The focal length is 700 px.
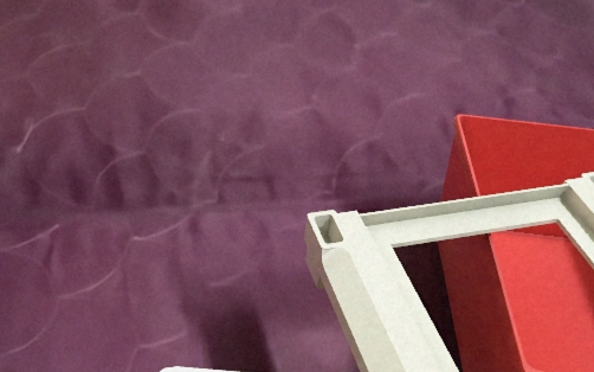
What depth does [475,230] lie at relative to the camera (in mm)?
645

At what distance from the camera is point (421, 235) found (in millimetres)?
634

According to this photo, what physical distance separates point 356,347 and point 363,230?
0.364 ft

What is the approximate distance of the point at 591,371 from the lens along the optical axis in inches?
29.23

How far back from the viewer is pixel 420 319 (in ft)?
1.85

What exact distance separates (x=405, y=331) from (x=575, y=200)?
0.773 ft

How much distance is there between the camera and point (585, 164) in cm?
83.4

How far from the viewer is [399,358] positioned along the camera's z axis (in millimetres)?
517

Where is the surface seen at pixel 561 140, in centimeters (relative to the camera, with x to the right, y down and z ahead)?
(28.2, -4.8, 81.7)

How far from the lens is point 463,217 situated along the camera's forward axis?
2.152 feet

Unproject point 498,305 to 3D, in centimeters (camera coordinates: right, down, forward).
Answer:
(16.8, 10.1, 62.0)

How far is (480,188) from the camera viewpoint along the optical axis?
849mm

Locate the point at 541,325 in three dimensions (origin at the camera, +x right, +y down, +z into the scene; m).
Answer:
(0.253, 0.148, 0.779)

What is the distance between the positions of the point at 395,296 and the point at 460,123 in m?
0.29

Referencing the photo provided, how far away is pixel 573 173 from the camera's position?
84.0cm
